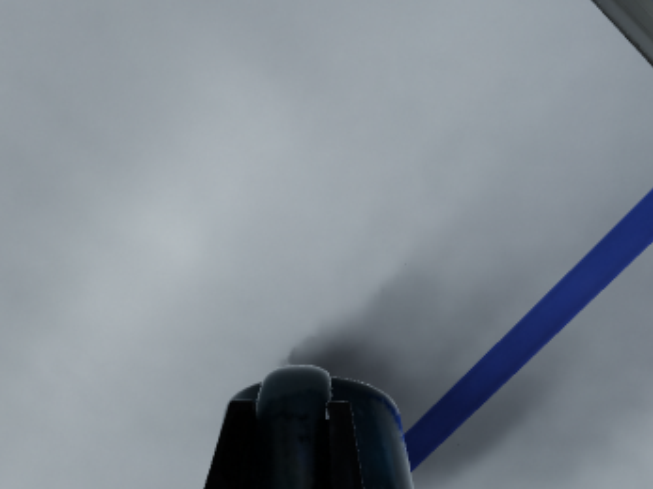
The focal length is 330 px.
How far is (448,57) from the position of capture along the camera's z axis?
0.189 metres

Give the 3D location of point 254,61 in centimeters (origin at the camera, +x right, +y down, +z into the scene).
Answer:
(-3.9, -9.4, 18.6)

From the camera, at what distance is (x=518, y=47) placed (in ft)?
0.623

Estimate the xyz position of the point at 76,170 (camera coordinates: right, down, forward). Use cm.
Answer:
(-14.3, -4.0, 18.7)

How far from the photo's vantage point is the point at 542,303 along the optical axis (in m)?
0.201

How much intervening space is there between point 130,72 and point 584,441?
13.92 inches

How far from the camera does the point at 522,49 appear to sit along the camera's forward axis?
190 millimetres

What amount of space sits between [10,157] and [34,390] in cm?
14.5

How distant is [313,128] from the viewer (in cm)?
18.9

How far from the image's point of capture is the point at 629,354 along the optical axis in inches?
8.09

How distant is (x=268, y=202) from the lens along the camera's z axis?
192mm

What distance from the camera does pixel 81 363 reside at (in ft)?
0.640

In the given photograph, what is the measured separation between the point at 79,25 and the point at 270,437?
8.78 inches

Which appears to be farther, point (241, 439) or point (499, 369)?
point (499, 369)

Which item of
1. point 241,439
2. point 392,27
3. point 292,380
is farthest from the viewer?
point 392,27

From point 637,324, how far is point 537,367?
63 mm

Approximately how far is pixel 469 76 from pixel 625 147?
0.095 metres

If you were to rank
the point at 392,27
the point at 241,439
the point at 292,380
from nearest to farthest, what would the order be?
the point at 241,439 → the point at 292,380 → the point at 392,27

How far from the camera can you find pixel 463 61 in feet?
0.622

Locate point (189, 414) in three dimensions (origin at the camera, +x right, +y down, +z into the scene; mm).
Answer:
(-92, 114, 200)

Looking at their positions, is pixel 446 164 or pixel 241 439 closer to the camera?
pixel 241 439

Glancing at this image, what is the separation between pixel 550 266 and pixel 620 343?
6.9cm
